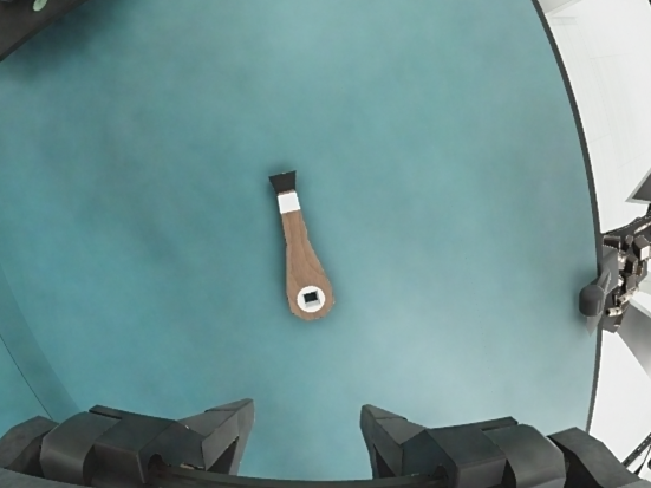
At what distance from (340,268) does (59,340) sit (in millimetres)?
200

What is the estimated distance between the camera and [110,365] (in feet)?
0.60

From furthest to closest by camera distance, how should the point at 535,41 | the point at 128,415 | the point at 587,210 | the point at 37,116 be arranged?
the point at 587,210 → the point at 535,41 → the point at 37,116 → the point at 128,415

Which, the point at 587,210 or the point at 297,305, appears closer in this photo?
the point at 297,305

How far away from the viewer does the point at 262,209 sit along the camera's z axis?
17.8 centimetres

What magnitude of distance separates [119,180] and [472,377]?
271 mm

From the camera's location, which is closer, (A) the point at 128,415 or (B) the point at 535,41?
(A) the point at 128,415

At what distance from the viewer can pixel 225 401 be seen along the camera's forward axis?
197 mm

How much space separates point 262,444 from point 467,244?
7.76 inches

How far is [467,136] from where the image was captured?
18.7cm

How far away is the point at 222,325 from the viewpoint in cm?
18.7

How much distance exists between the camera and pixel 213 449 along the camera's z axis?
8.5 centimetres

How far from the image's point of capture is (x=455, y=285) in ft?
0.67

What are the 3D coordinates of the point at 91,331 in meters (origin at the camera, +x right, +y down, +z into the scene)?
(-0.152, 0.058, 0.176)

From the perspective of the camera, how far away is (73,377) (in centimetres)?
17.9

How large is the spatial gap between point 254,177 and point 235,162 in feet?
0.04

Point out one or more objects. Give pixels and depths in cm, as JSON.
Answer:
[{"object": "foreleg", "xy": [298, 261], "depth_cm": 17.9}]

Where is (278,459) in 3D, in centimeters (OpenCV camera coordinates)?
(-3.5, 16.0, 21.3)
